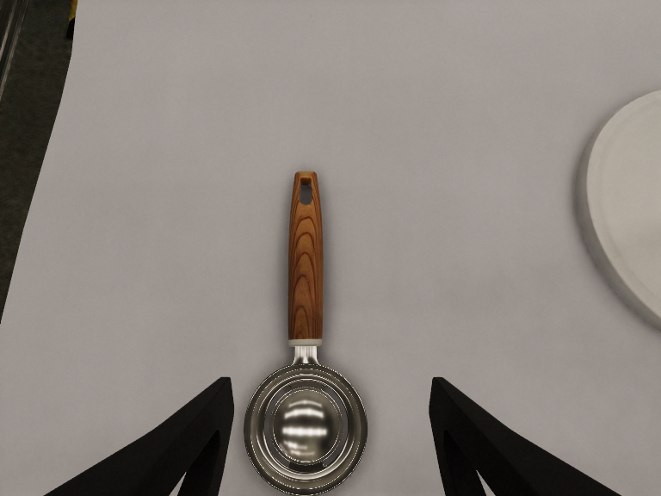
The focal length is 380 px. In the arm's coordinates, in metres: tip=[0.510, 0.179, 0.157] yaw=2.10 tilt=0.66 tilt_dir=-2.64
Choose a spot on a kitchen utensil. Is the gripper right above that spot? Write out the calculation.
Kitchen utensil: pixel (292, 432)
Where the gripper would land: (327, 372)
Error right in the picture ≈ -0.022 m
Error up in the picture ≈ -0.036 m
Picture right, in the arm's axes = (cos(yaw), sin(yaw)) = (cos(2.10), sin(2.10)) = (-0.505, 0.863)
Picture up, in the arm's axes = (-sin(yaw), cos(yaw)) = (-0.863, -0.505)
Move = error right · picture right + error up · picture up = -0.022 · (-0.505, 0.863) + (-0.036) · (-0.863, -0.505) = (0.042, -0.001) m
Goal = tip + move = (0.510, 0.179) + (0.042, -0.001) = (0.552, 0.178) m
Distance to move = √(0.042² + (-0.001)²) = 0.042 m
Lined up (within 0.02 m)? 0.042 ≥ 0.02, so no
